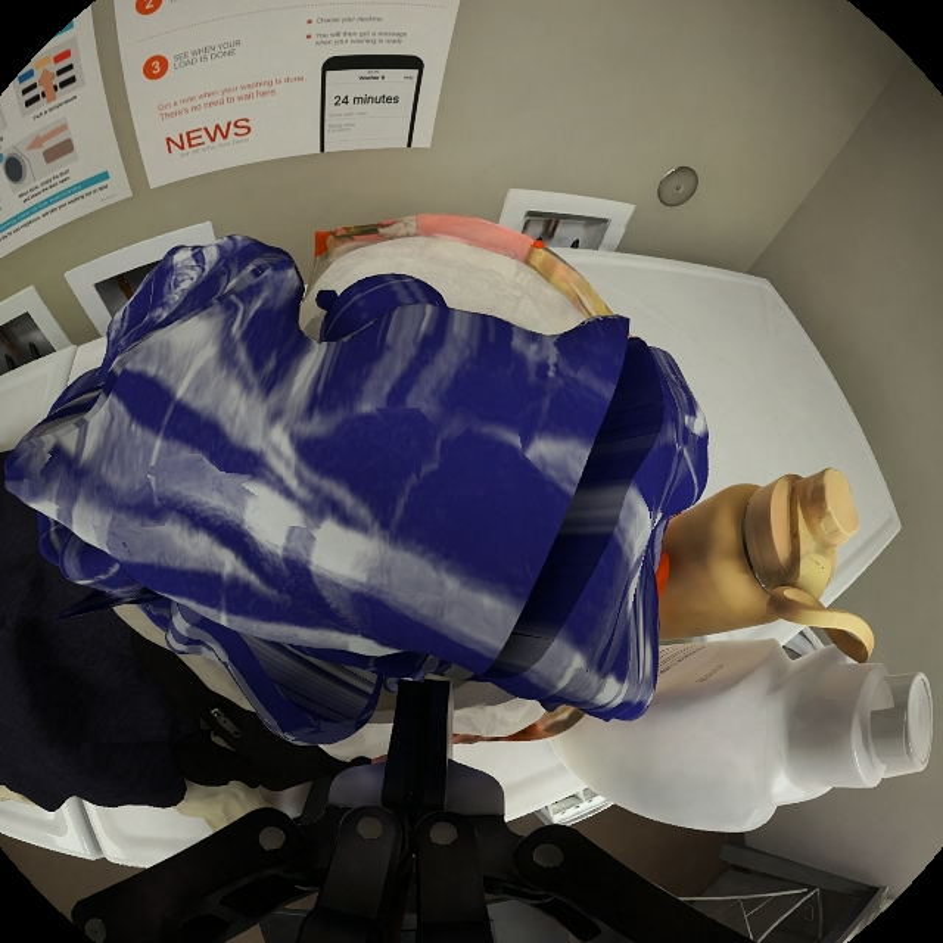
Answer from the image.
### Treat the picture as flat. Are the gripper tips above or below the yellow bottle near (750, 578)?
In the picture, the gripper tips are below the yellow bottle near (750, 578).

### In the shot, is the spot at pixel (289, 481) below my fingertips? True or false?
False.

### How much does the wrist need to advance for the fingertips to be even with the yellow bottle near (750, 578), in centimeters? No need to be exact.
Looking down the gripper's axis, the fingertips are behind the yellow bottle near (750, 578) by 8 cm.

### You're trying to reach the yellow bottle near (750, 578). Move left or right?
To bring the tool in line with the yellow bottle near (750, 578), nudge it right.

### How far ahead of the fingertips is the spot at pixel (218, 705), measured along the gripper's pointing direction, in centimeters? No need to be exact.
Projected onto the approach axis, the distance from the fingertips to the spot at pixel (218, 705) comes to 5 cm.

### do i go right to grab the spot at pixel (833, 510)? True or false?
true

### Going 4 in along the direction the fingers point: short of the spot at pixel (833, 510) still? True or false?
false

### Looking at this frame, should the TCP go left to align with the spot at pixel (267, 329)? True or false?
true

